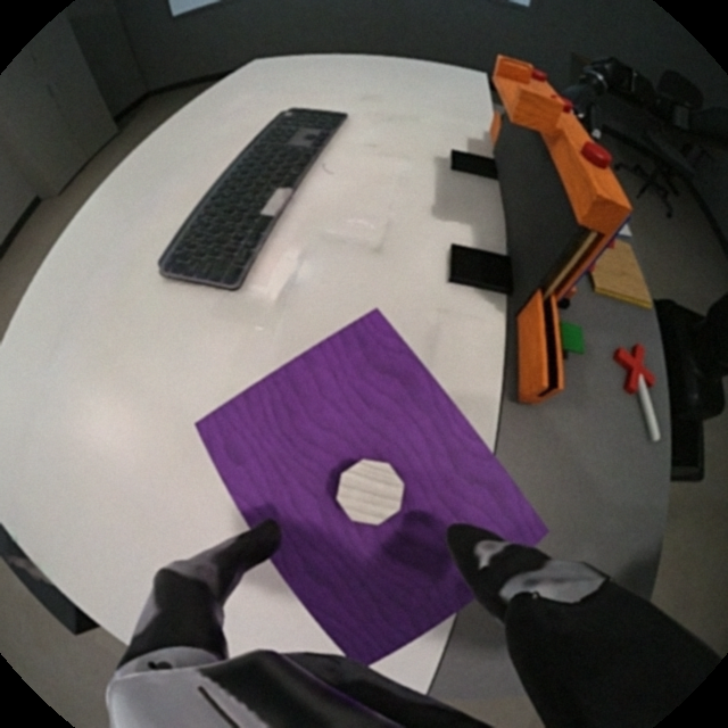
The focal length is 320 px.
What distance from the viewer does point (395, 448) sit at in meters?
0.133

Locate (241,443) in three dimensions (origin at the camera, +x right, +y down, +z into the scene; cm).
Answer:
(-5.5, 3.5, 13.4)

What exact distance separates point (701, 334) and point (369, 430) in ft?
2.258

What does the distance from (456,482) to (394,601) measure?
0.192ft

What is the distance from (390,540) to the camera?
11.9cm

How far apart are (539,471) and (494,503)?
0.163m

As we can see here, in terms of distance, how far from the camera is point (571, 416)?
0.866 feet

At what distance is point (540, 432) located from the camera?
0.259 m

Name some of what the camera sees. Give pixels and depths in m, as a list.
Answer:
- cross (629, 361): 0.272 m
- keyboard (224, 237): 0.330 m
- panel (556, 179): 0.204 m
- purple box (380, 528): 0.121 m

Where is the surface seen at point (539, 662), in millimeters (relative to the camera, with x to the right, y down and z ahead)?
(30, 51, 32)

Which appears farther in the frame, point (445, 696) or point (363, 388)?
point (445, 696)

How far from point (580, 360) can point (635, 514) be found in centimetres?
18.1

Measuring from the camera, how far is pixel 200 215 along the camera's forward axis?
1.118 feet

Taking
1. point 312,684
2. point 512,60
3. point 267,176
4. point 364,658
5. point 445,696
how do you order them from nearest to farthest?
point 312,684 → point 364,658 → point 445,696 → point 512,60 → point 267,176

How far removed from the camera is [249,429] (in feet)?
0.446

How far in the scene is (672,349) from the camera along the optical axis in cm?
44.1

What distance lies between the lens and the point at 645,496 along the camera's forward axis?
8.97 inches

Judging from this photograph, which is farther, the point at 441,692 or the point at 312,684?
the point at 441,692
